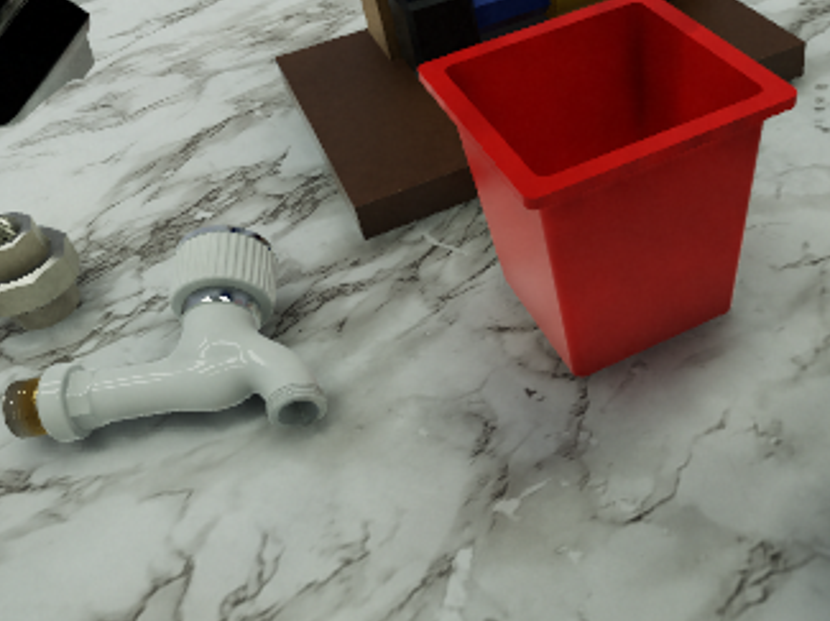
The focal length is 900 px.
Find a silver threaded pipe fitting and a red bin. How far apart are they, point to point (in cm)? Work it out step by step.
Silver threaded pipe fitting: at (31, 290), depth ~ 35.1 cm
Red bin: at (647, 134), depth ~ 34.7 cm
Offset in the image plane ~ 24.7 cm
Depth offset = 35.1 - 34.7 = 0.4 cm
Straight-line distance = sqrt(offset in the image plane**2 + depth offset**2) = sqrt(24.7**2 + 0.4**2) = 24.7 cm
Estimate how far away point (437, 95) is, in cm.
29.0
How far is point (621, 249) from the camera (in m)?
0.28
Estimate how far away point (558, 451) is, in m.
0.29
